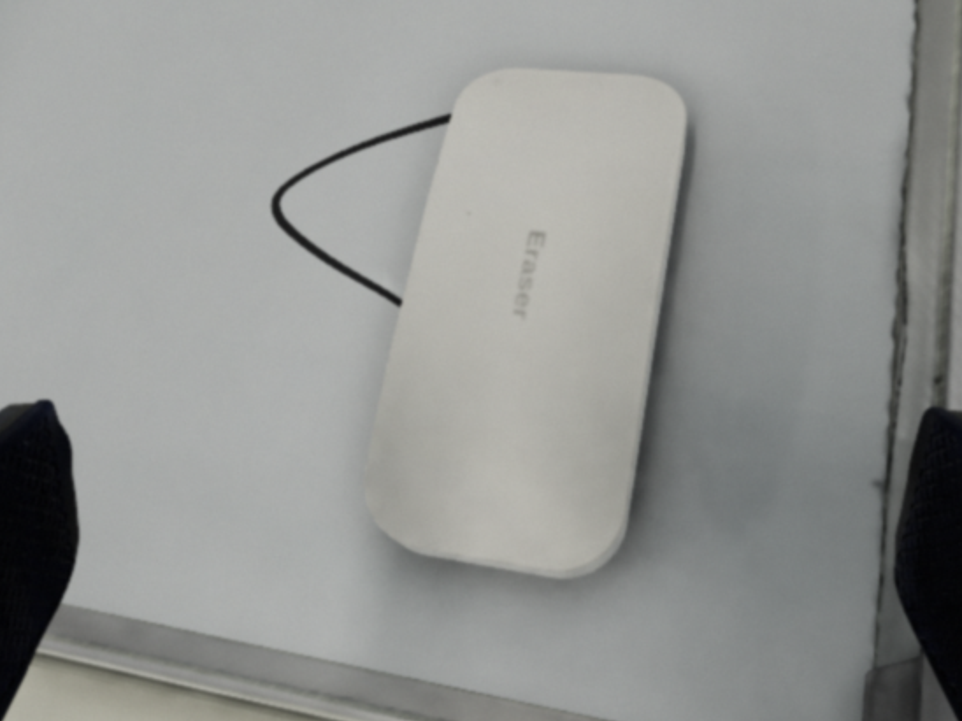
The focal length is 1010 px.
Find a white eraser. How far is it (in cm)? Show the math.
Pixel: (539, 225)
Opposite edges: (403, 294), (656, 336)
Apparent size = √((656 − 403)² + (336 − 294)²) = 256 px
Real size ≈ 6.0 cm
Distance from the camera = focal length × real size ÷ apparent size = 1010 × 6.0 ÷ 256 = 23.7 cm
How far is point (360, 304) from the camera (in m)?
0.27
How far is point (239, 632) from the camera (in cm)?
24.6
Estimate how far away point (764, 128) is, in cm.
27.3
